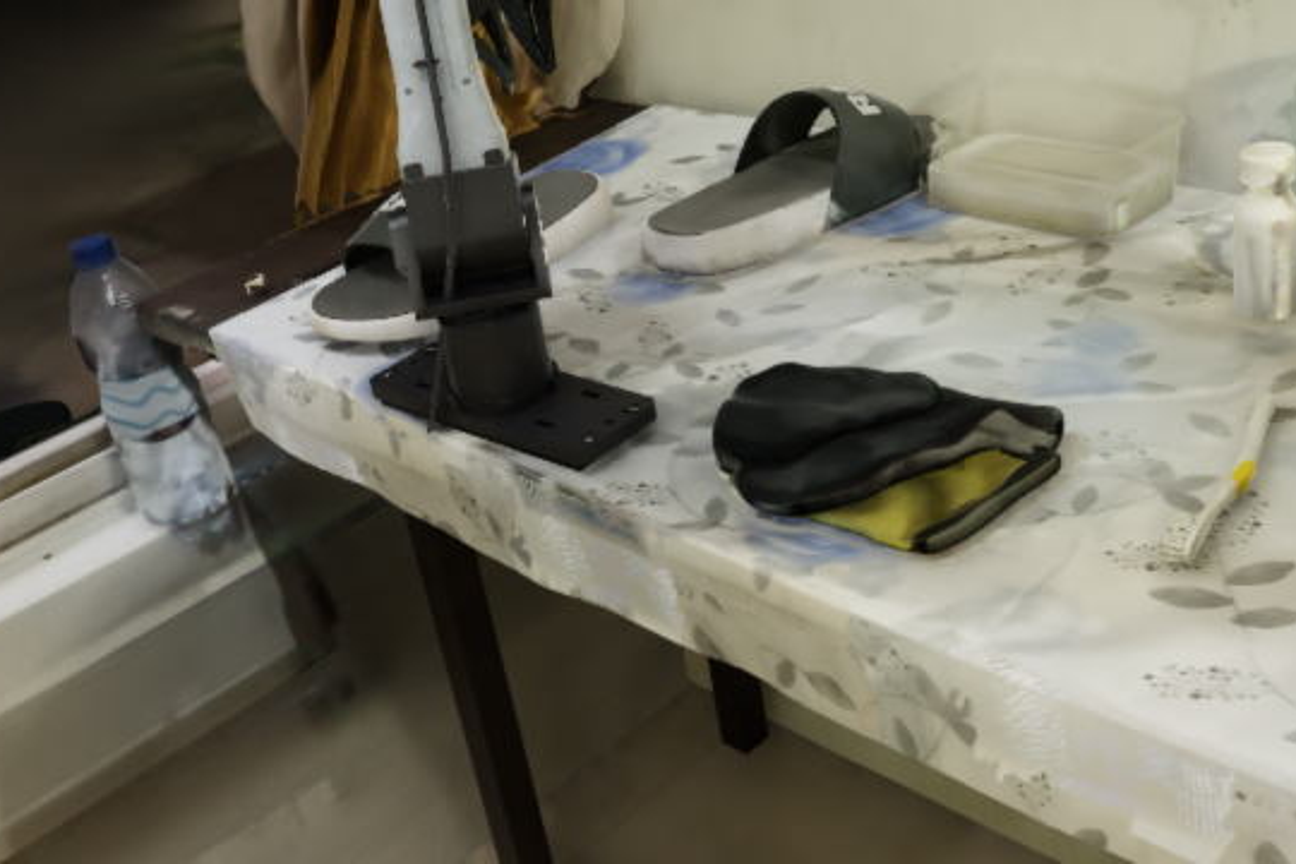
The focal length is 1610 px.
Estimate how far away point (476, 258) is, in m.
0.945
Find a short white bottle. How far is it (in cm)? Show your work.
Location: (1275, 274)
Edge pixels: (1268, 190), (1268, 321)
Size in the image = 321 - 190 = 131 px
Physical size ≈ 7.9 cm
Distance = focal length · physical size / size in the image = 1610 · 7.9 / 131 = 97.1 cm
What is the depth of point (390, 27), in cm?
90.9
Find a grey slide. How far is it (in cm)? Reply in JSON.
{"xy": [862, 154], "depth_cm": 118.2}
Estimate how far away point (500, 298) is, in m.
0.948
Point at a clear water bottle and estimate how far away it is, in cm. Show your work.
Location: (174, 416)
Edge pixels: (101, 266), (197, 520)
Size in the image = √((197 - 101)² + (520 - 266)²) = 272 px
Physical size ≈ 23.0 cm
Distance = focal length · physical size / size in the image = 1610 · 23.0 / 272 = 136.1 cm
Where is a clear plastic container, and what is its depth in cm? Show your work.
Location: (1093, 142)
Edge pixels: (936, 145), (1175, 178)
Size in the image = √((1175 - 936)² + (178 - 145)²) = 241 px
Physical size ≈ 16.9 cm
Distance = focal length · physical size / size in the image = 1610 · 16.9 / 241 = 112.9 cm
